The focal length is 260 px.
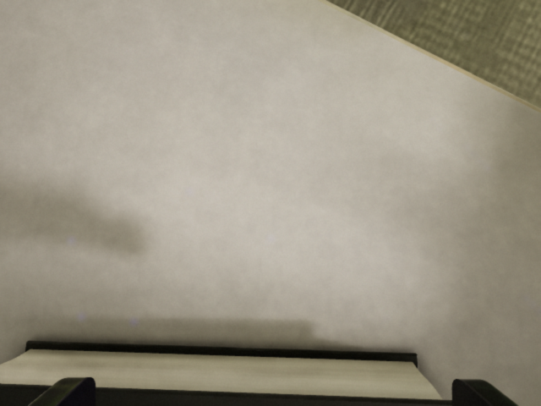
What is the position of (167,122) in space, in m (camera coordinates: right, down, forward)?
(-0.073, -0.057, 0.182)

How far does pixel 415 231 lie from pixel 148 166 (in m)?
0.18

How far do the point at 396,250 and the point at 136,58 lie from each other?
227mm

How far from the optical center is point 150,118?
7.20 inches

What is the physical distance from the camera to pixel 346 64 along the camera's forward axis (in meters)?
0.18

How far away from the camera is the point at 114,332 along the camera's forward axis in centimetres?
16.4

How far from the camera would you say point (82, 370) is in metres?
0.14

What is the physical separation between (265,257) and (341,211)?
58 mm

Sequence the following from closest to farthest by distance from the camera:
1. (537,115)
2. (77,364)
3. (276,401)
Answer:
(276,401)
(77,364)
(537,115)

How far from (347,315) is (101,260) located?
6.48 inches

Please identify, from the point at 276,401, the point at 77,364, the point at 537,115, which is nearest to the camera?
the point at 276,401

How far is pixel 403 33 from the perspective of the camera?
26.14 inches

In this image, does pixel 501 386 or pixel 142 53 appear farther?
pixel 142 53

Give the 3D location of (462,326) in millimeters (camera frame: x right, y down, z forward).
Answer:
(116, 75, 155)

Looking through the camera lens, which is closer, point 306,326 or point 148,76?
point 306,326

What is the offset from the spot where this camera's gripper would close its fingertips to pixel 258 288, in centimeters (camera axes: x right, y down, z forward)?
(-0.9, 0.3, 8.9)

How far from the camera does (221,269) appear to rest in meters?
0.17

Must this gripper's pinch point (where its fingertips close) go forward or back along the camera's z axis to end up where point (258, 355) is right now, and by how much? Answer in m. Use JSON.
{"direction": "forward", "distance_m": 0.080}

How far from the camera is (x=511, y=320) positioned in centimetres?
15.4

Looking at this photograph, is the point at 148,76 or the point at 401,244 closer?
the point at 401,244

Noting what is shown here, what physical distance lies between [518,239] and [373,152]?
0.10 meters

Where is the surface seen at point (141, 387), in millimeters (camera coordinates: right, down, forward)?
(-63, 91, 126)

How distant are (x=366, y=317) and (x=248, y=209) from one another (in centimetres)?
10.1

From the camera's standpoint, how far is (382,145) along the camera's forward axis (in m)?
0.17

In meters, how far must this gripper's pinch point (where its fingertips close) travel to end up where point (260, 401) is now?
0.05

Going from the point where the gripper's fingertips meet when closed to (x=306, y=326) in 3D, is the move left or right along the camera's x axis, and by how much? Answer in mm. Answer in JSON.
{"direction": "right", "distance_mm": 21}

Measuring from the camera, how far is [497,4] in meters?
0.66
